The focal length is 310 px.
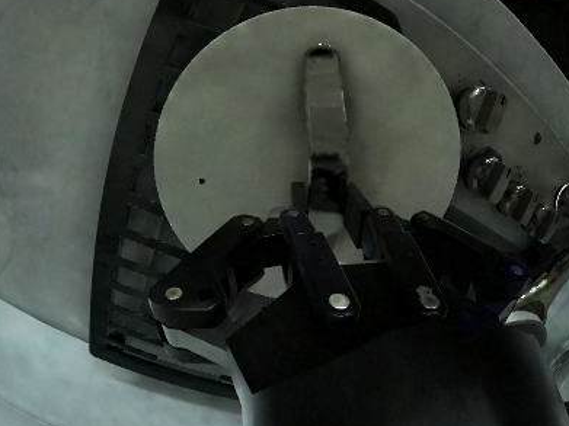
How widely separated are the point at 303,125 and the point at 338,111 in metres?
0.025

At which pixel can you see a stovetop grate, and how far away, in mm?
[163,45], 178 mm

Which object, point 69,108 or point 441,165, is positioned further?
point 69,108

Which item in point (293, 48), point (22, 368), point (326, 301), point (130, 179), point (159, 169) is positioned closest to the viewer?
point (326, 301)

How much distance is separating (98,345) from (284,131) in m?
0.352

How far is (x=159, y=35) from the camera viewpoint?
0.573 ft

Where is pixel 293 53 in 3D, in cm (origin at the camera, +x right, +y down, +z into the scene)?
(0.5, -8.5, 15.1)

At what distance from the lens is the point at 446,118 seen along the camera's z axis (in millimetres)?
172

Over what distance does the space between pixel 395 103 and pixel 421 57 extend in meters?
0.034

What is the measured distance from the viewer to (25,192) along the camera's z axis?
265 mm

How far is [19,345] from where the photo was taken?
0.311 m

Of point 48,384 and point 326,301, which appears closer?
point 326,301

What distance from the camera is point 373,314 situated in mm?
80

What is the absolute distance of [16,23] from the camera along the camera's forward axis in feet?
0.592

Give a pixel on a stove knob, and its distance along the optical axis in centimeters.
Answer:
(515, 208), 26.5 centimeters

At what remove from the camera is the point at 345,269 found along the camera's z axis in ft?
0.328

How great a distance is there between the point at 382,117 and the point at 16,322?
551mm

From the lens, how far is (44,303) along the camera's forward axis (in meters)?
0.346

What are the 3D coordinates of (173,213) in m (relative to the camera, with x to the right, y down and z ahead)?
(-0.071, 0.000, 0.192)
